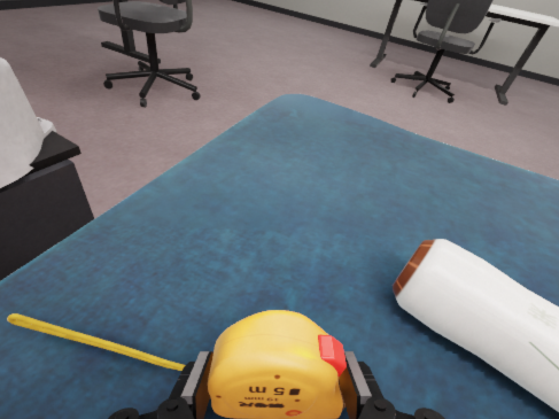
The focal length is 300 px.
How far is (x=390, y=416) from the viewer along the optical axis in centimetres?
12.1

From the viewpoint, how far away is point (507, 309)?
0.618ft

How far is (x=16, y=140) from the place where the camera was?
0.932 ft

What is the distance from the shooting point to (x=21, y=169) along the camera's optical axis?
28.7 centimetres

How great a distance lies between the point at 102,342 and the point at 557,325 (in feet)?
0.896

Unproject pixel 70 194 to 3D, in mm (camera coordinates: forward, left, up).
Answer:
(336, 236, 17)

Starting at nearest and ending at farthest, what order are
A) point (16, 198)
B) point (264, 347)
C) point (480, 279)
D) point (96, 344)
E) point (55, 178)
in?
point (264, 347), point (96, 344), point (480, 279), point (16, 198), point (55, 178)

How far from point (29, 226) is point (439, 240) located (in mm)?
393

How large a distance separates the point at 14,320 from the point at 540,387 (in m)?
0.309

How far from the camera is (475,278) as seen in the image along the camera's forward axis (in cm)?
19.8

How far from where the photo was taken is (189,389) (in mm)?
136

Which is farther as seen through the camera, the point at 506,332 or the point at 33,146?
the point at 33,146

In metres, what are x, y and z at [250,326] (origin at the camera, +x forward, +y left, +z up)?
(0.148, 0.014, -0.059)

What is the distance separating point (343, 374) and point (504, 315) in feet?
0.369

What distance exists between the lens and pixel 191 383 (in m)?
0.140

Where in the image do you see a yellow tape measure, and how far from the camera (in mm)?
(296, 357), 138 mm

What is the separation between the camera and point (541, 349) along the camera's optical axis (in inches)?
7.05

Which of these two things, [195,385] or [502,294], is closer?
[195,385]
